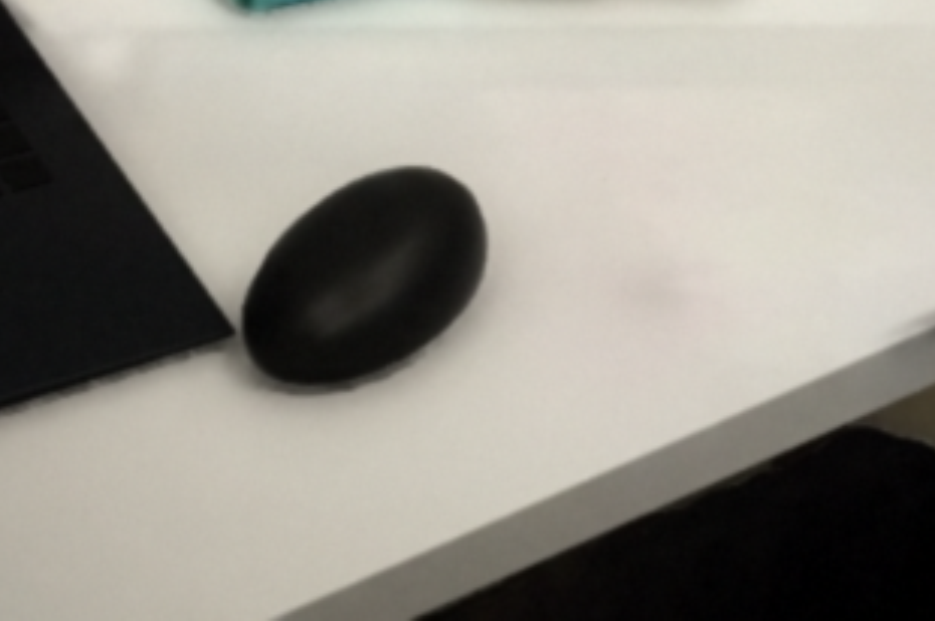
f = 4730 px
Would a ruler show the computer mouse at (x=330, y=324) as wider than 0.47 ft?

nope

